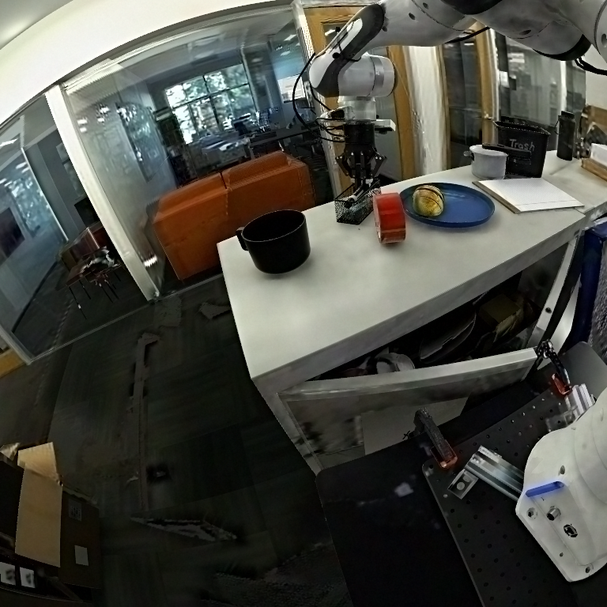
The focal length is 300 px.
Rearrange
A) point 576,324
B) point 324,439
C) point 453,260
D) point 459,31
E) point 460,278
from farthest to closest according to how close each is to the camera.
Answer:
point 576,324 > point 324,439 > point 453,260 > point 460,278 > point 459,31

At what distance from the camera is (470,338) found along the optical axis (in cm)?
75.2

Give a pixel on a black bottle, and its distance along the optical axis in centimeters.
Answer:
(567, 149), 80.5 centimeters

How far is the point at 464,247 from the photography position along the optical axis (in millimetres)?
517

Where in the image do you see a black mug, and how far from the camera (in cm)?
(283, 247), 51.6 cm

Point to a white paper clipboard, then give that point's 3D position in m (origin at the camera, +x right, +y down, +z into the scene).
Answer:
(517, 190), at (0.620, -0.329, 0.657)

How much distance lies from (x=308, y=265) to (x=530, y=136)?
0.839 metres

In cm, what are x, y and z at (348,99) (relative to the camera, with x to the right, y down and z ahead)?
(9.9, -45.5, 54.5)

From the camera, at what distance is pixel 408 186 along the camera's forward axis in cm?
78.5

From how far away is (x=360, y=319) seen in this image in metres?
0.440

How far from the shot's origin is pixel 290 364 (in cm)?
41.0

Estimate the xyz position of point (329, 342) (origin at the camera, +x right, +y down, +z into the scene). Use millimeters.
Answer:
(37, 56, 420)

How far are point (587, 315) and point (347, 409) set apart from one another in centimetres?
82.8

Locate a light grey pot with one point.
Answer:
[498,166]

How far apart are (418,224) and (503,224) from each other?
20.8cm

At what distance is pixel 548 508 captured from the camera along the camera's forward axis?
199 mm

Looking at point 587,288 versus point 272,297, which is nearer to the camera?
point 272,297

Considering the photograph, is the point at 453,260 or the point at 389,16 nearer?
the point at 389,16

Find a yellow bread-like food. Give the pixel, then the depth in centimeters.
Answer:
(429, 205), 61.1 centimeters

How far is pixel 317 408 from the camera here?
473mm

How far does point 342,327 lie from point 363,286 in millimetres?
98

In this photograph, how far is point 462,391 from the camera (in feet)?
1.430
